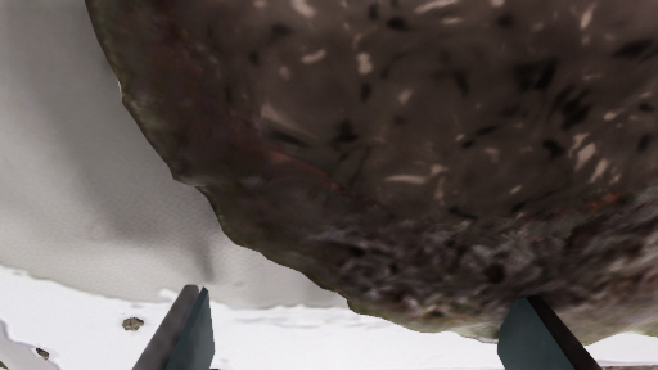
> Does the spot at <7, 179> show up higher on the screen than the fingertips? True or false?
True.
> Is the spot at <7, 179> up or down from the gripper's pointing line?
Up.
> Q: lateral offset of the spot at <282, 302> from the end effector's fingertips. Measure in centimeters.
2.4 cm to the left.
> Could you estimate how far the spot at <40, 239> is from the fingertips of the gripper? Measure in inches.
Roughly 3.7 in.
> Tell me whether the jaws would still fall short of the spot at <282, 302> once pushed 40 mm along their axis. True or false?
False.
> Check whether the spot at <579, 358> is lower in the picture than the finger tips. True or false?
True.
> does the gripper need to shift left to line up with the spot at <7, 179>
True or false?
True.
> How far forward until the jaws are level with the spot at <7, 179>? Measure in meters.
Roughly 0.007 m.
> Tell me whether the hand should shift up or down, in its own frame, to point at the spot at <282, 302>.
Down.
